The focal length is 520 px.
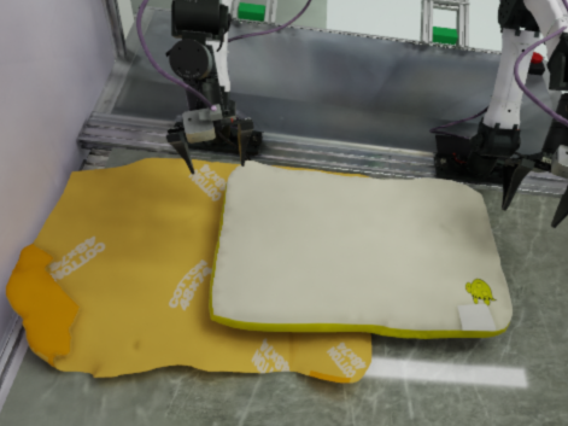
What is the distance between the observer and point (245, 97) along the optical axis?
1311 mm

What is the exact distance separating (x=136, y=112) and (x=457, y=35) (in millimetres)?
957

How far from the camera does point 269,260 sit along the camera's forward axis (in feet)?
2.98

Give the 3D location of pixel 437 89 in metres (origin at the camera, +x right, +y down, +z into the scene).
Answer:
(0.413, -0.331, 1.383)

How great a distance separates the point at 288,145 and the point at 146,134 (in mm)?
323

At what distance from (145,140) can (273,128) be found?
292mm

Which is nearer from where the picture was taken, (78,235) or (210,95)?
(210,95)

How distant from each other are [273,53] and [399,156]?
0.47m

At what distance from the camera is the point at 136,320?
91.9 cm

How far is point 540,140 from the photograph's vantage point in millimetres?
1284

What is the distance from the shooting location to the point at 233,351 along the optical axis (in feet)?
2.90

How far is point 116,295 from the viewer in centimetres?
94.7

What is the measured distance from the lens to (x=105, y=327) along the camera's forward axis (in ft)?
2.97

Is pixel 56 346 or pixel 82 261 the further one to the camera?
pixel 82 261

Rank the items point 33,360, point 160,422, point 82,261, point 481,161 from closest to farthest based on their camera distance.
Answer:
1. point 160,422
2. point 33,360
3. point 82,261
4. point 481,161

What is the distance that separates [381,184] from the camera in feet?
3.48

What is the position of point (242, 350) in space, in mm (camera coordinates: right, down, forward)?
(-69, 234, 889)

